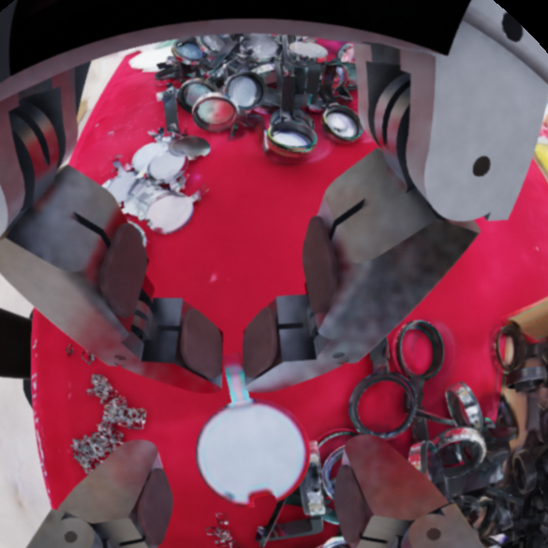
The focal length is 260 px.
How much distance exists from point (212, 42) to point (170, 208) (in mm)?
345

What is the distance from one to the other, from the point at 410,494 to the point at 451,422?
15.1cm

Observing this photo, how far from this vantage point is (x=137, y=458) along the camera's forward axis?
8.0cm

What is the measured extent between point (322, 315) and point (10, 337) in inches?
24.22

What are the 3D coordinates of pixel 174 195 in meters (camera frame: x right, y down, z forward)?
(-0.123, -0.102, 0.309)

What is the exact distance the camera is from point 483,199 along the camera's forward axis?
0.044 m

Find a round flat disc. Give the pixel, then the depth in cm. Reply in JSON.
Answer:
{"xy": [274, 449], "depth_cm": 11.6}

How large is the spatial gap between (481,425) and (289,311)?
0.816 feet

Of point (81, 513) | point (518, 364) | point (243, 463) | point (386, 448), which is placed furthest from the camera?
point (518, 364)

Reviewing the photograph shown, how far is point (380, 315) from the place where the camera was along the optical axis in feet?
0.250

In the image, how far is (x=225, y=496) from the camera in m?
0.098

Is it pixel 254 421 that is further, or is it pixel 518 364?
pixel 518 364

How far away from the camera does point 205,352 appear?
11.8 cm

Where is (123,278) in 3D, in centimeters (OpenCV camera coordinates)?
(-4.6, 0.1, 7.2)

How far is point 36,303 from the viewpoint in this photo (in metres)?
0.058

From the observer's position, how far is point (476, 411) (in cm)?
18.0

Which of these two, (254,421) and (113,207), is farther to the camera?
(254,421)

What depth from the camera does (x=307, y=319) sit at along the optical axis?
11.3 cm
